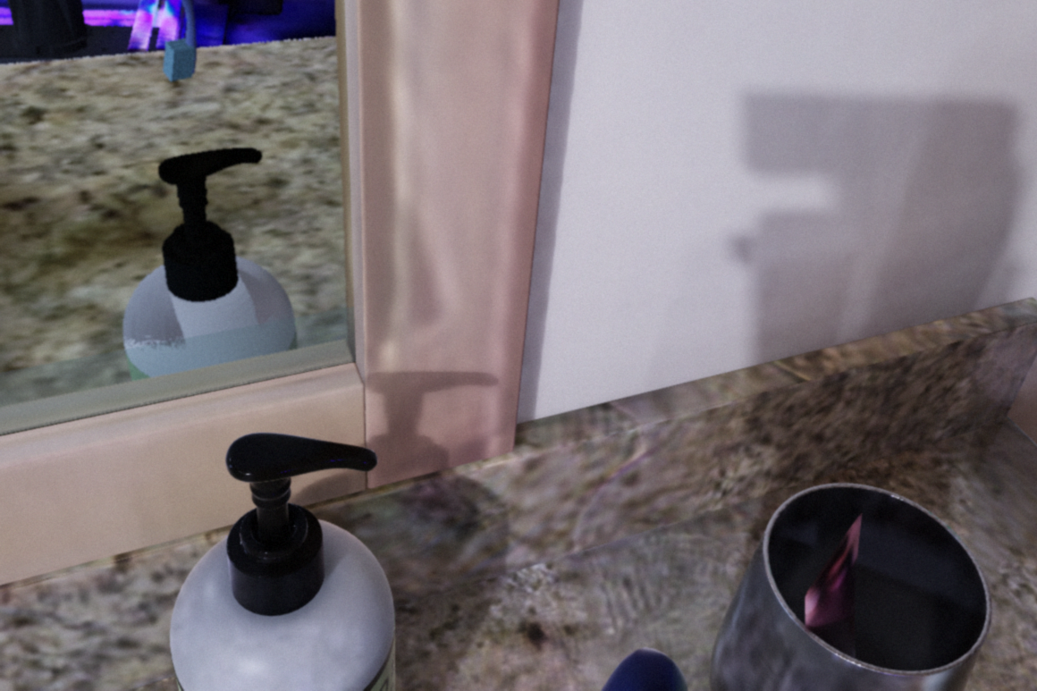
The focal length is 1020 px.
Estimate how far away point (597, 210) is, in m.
0.382
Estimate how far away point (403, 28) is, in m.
0.285
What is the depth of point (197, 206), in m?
0.307
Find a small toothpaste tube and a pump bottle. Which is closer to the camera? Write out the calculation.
Small toothpaste tube: at (837, 573), depth ~ 33.4 cm
Pump bottle: at (281, 624), depth ~ 29.3 cm
Depths: 29.3 < 33.4
Closer: pump bottle
